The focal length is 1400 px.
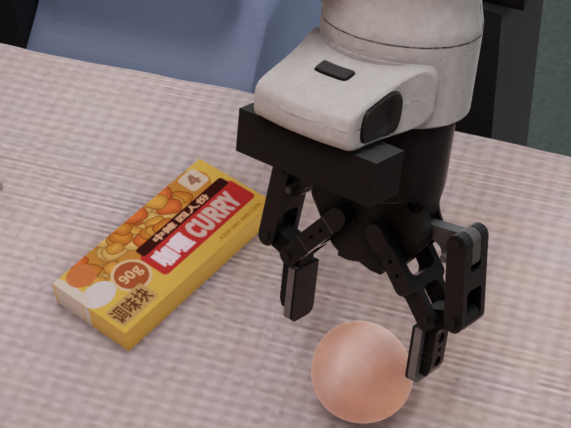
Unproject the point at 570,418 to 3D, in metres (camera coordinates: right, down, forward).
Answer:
(0.178, 0.128, 0.874)

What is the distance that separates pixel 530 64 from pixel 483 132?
11.7 cm

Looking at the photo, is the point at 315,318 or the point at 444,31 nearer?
the point at 444,31

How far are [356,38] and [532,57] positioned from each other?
2.078ft

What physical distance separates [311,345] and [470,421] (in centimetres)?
11.7

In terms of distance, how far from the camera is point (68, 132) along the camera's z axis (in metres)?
1.069

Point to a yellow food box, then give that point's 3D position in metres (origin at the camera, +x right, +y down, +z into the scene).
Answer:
(207, 215), at (-0.054, 0.001, 0.977)

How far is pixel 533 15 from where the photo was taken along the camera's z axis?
1.273 m

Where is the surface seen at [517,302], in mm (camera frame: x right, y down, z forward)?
(156, 60, 938)

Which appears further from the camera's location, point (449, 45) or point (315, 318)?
point (315, 318)

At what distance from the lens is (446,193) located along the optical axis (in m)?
1.009

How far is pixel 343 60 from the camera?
72.8 cm

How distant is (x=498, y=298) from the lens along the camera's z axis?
0.942 metres

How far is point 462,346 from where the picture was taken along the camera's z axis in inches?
36.05

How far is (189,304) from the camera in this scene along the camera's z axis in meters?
0.950

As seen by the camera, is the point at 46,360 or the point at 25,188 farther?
the point at 25,188

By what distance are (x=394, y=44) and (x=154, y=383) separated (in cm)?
30.8

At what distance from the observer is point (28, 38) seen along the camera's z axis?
1443mm

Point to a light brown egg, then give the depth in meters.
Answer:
(366, 370), 0.834 meters
